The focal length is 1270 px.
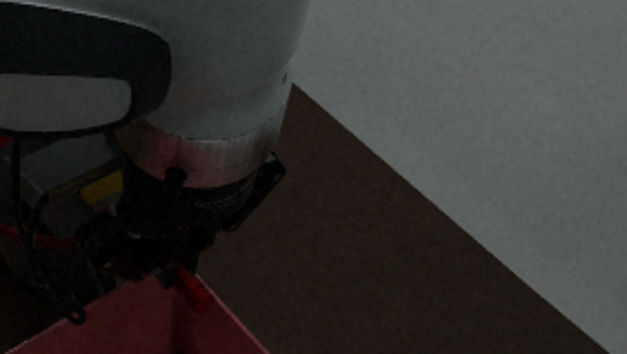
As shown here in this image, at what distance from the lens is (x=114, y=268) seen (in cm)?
71.7

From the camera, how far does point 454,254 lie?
1.041m

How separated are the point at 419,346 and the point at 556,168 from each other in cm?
22.5

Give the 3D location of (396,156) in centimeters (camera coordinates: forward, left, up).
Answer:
(111.5, -7.1, 1.8)

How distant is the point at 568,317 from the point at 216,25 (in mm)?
562

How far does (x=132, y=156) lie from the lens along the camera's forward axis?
2.074 feet

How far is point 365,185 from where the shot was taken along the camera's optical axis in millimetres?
1089

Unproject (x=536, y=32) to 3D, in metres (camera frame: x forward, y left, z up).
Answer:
(1.229, -0.209, 0.137)

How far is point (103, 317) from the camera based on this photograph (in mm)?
886

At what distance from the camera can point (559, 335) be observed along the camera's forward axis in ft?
3.255

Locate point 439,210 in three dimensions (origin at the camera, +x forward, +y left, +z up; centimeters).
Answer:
(107.3, -10.3, -2.7)

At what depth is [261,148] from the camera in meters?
0.627

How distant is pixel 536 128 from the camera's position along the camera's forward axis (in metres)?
1.142

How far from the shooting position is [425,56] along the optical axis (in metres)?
1.202
